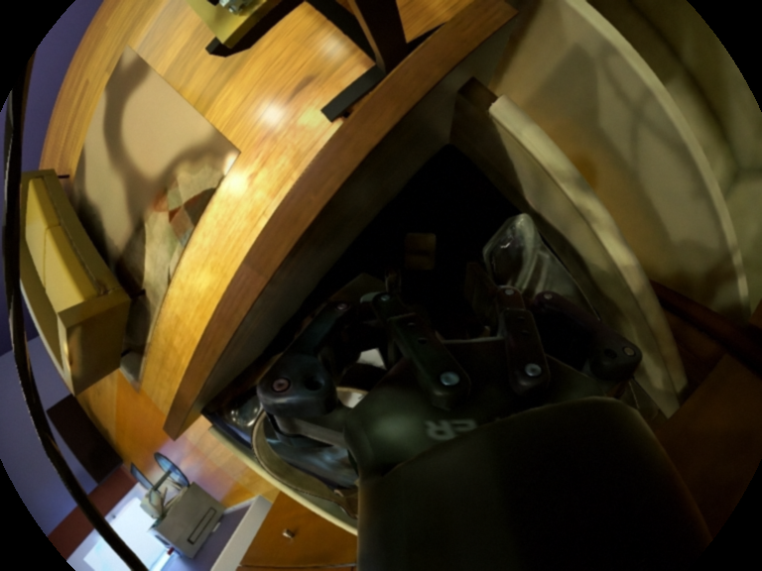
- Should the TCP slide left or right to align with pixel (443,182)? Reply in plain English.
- In the photo, pixel (443,182) is found to the right of the gripper.
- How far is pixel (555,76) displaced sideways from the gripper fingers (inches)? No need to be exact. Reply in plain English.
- Lining my fingers up with pixel (555,76) takes a sideways move of 4 in right.
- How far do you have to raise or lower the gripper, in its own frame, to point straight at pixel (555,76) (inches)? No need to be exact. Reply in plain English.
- In the end effector frame, the vertical misalignment between the approach axis and pixel (555,76) is 6 in up.
